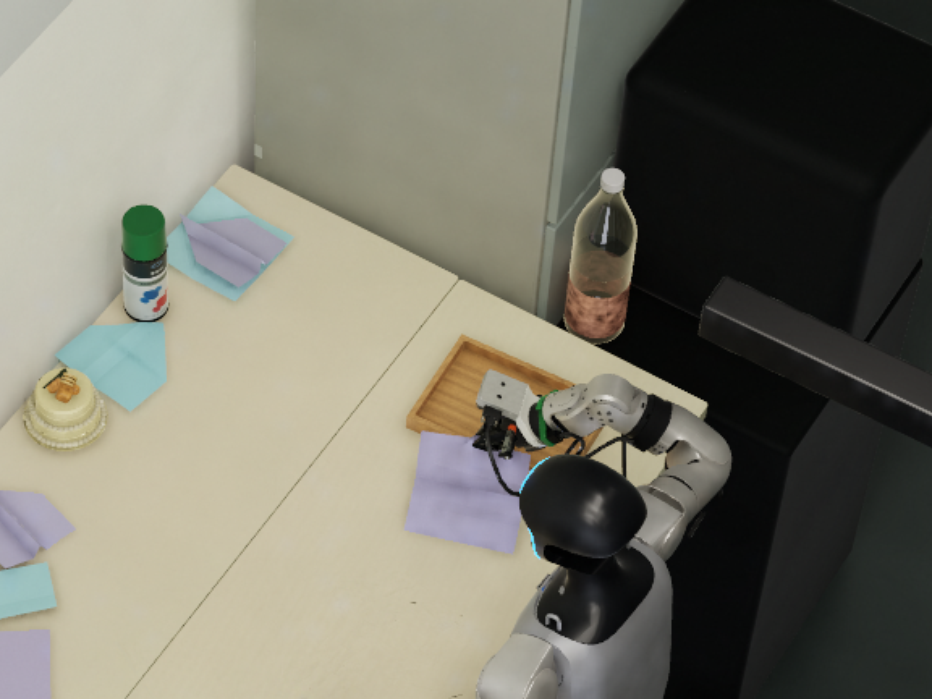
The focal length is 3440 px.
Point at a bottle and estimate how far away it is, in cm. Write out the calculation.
Position in the image: (609, 217)
Opposite edges: (571, 251), (634, 260)
Span in the image = sqrt((634 - 571)^2 + (260 - 251)^2) = 64 px
Physical span: about 8.5 cm
Distance = focal length * physical span / span in the image = 3440 * 8.5 / 64 = 456.9 cm
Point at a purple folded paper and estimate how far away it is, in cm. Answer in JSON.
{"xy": [232, 254], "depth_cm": 475.3}
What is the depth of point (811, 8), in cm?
455.9
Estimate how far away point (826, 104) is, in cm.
445.6
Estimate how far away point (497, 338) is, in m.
4.685
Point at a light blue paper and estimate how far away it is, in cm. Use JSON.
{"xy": [216, 203], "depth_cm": 480.7}
